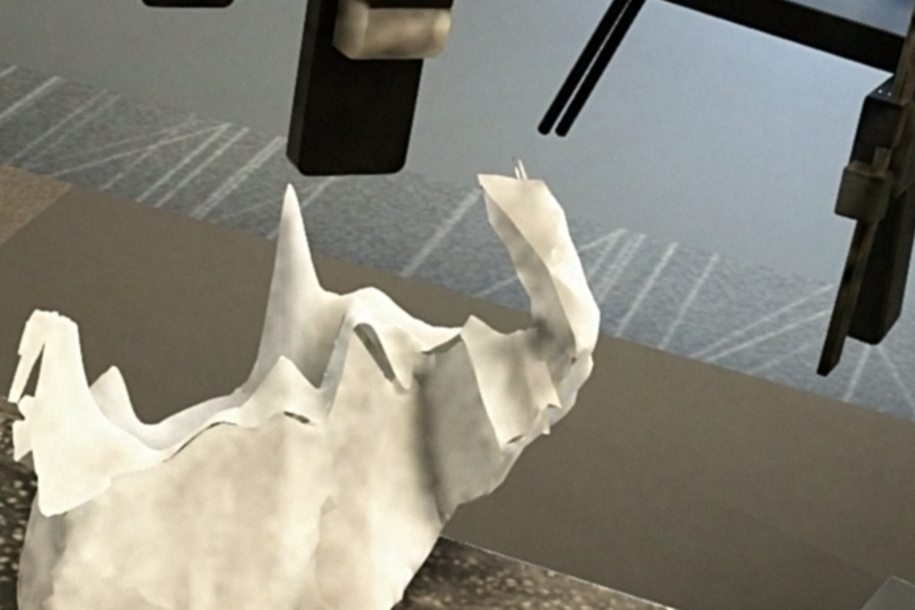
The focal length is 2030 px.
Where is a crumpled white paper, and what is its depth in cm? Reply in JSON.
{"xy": [163, 534], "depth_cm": 42.1}
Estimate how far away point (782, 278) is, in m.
2.346
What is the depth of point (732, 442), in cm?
203.6
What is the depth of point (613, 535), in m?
1.889
